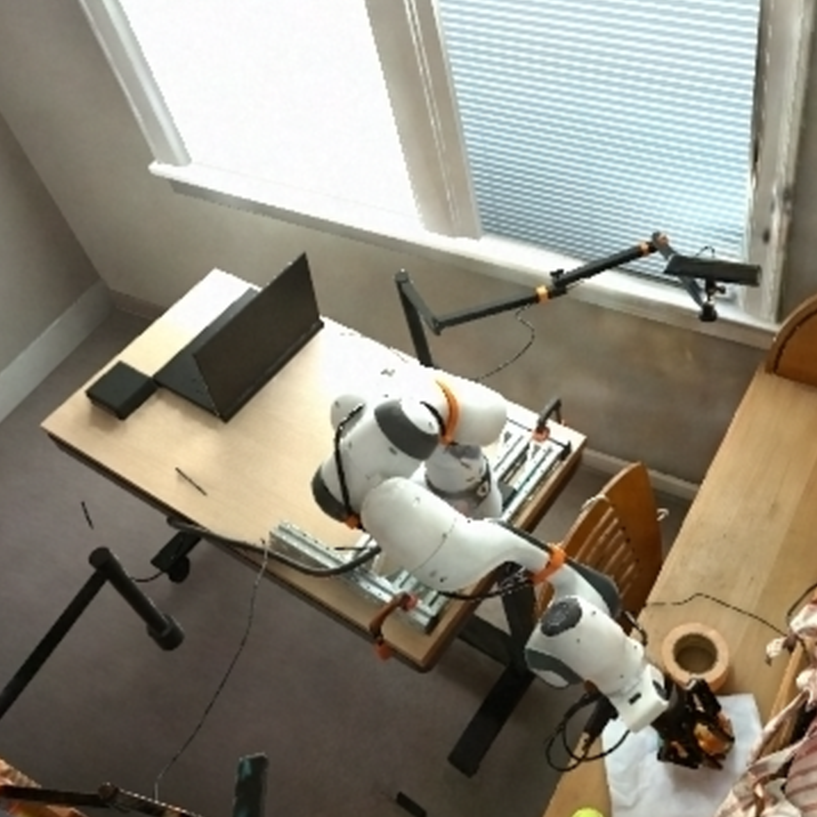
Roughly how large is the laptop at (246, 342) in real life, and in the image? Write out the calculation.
Real span ≈ 41.4 cm
Opposite edges: (187, 402), (311, 278)
Apparent span = √((311 - 187)² + (402 - 278)²) = 175 px
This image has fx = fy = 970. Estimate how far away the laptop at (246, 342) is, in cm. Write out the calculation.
Depth = focal length × real span / apparent span = 970 × 41.4 / 175 = 229.5 cm
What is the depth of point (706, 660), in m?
1.765
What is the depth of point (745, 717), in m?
1.681
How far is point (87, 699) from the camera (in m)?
2.677
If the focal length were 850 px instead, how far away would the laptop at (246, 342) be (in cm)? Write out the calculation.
Depth = focal length × real span / apparent span = 850 × 41.4 / 175 = 201.1 cm
